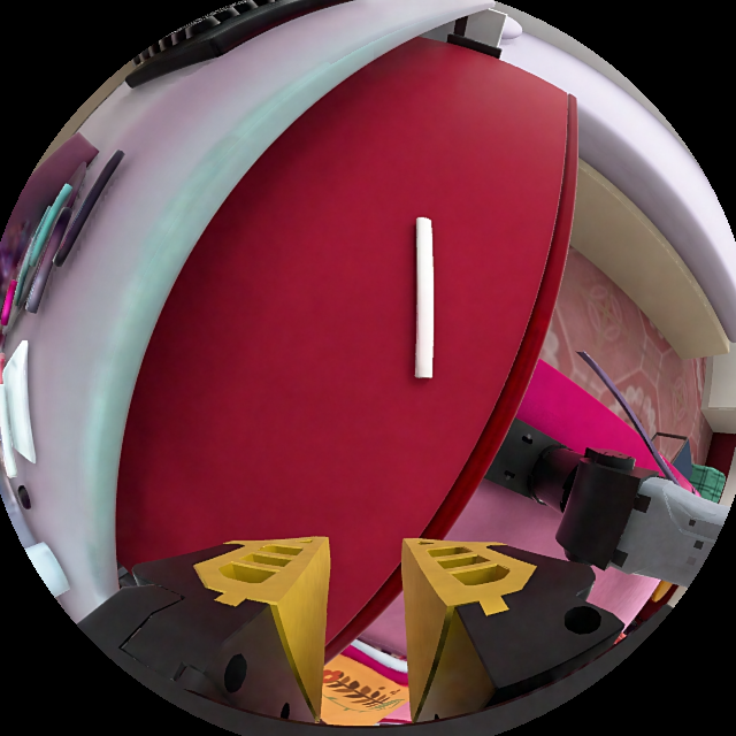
Input: How far from the camera would you say the white stick near (426, 231) is? Give it in metres.
Output: Approximately 0.119 metres.
Input: What's the distance to the surface at (454, 481) from the camera position? Give it in metres.
Output: Approximately 0.114 metres.
Input: Between the white stick near (426, 231) and the surface at (661, 407), how far is it? Give it in metres.
Output: Approximately 1.544 metres.
Input: what is distance of the surface at (274, 446) to the camera
Give it in metres.
Output: Approximately 0.118 metres.
